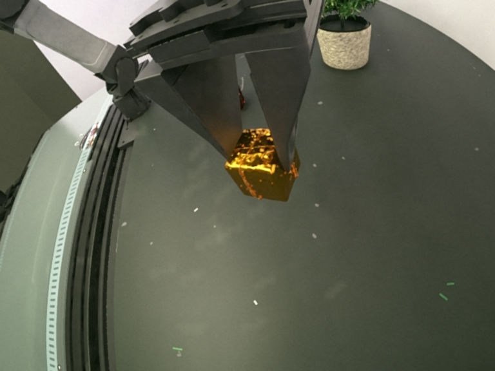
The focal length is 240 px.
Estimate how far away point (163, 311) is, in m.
0.206
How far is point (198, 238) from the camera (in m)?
0.241
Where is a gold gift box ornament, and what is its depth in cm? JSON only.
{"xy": [259, 153], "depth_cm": 12.9}
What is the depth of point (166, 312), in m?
0.204
